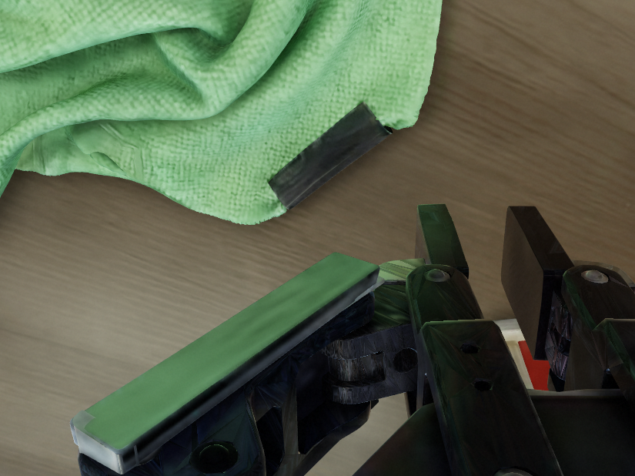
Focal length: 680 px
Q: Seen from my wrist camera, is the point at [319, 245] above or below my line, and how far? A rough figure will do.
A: down 4 centimeters
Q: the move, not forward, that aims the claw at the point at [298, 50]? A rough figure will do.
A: left 5 centimeters; up 4 centimeters
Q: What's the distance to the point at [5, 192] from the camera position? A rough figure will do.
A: approximately 26 centimeters
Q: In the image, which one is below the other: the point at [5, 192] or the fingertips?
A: the fingertips
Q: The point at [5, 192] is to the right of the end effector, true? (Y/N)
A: N
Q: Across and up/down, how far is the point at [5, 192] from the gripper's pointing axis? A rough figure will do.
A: left 17 centimeters; down 2 centimeters
